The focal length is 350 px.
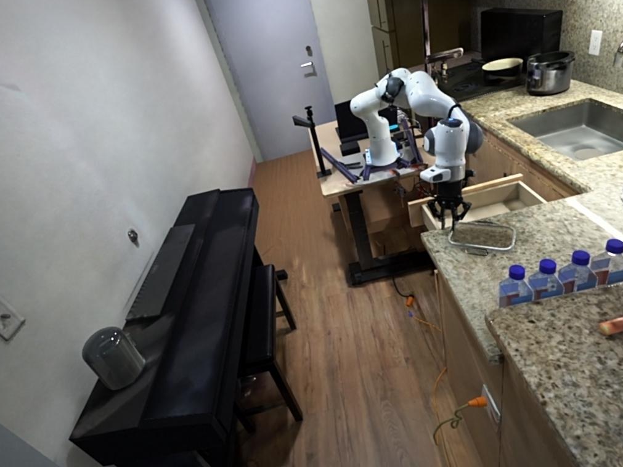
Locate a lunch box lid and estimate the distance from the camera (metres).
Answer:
(476, 242), 1.109 metres

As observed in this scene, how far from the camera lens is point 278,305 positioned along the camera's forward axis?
7.728 ft

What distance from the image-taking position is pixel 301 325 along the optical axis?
2171 millimetres

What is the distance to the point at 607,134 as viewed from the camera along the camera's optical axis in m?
1.658

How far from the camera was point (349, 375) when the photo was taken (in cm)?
183.5

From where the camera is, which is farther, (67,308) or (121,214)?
(121,214)

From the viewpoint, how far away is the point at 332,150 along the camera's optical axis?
7.710 ft

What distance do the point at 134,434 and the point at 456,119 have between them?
1.293m

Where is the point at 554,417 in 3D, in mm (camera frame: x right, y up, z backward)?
(398, -298, -600)

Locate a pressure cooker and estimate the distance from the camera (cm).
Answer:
[543,81], 180.6 cm

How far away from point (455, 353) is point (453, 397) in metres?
0.385

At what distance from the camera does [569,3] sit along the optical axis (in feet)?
5.866

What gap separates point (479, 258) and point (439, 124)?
0.421 metres

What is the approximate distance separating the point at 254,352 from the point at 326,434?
540 mm

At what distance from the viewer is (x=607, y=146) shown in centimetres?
160.1

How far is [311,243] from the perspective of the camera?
9.192 ft

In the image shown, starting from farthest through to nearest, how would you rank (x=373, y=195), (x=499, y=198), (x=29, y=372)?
1. (x=373, y=195)
2. (x=499, y=198)
3. (x=29, y=372)

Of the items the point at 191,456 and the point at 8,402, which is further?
the point at 191,456

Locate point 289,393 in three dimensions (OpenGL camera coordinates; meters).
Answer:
(-0.094, -0.695, -1.598)
